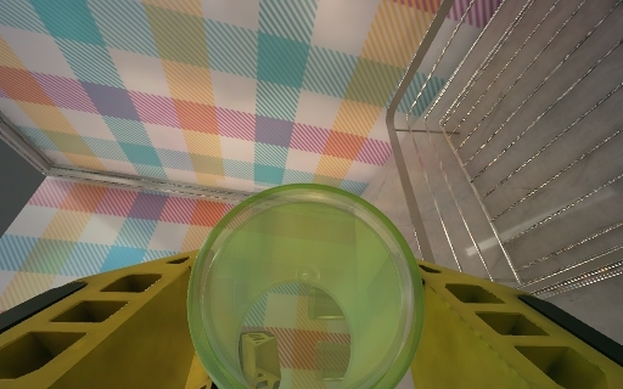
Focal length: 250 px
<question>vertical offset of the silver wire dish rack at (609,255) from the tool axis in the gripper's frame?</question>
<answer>Go 1.7 centimeters down.</answer>
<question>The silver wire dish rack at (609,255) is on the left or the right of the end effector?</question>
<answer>Right, judging by the image.</answer>
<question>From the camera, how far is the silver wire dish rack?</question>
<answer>I'd estimate 12.2 centimeters.</answer>
